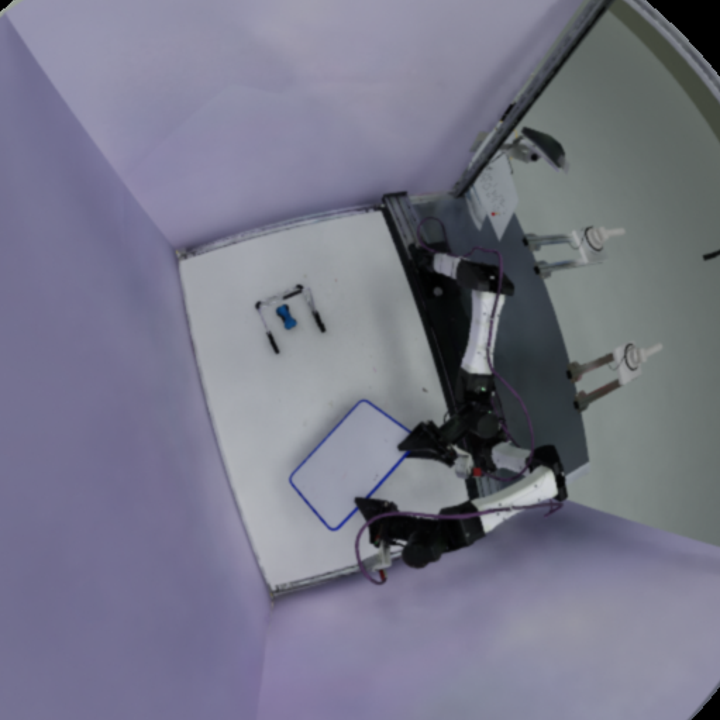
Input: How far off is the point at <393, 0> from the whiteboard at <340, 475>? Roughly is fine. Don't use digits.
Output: one hundred three centimetres
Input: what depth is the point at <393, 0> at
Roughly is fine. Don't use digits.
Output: thirty-seven centimetres
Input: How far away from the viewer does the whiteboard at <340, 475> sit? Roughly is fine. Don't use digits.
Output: seventy-nine centimetres
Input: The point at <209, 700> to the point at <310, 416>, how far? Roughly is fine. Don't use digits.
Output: seventy-eight centimetres
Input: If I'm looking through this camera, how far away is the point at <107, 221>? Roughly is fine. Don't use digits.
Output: fifty centimetres
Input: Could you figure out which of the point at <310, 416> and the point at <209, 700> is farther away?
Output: the point at <310, 416>
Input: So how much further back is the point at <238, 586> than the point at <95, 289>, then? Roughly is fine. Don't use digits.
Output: twenty-four centimetres
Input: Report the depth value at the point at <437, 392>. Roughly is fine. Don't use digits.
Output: one hundred six centimetres
